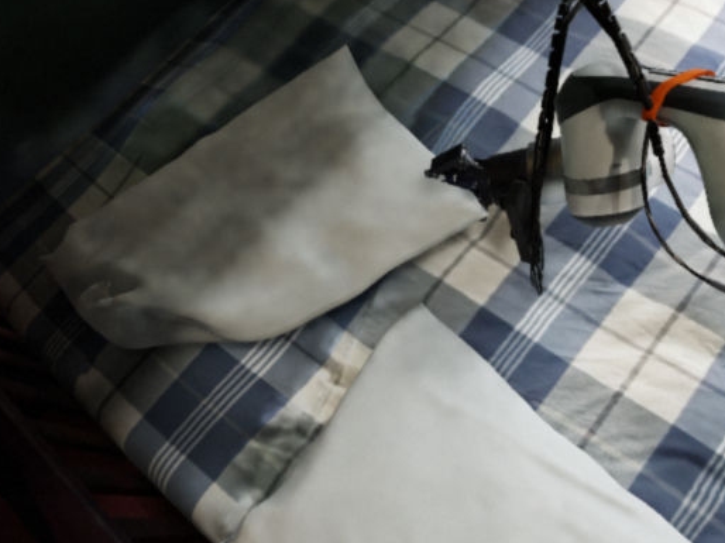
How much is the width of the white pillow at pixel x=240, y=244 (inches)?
22.0 inches
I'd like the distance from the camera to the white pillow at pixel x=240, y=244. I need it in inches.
28.8 inches
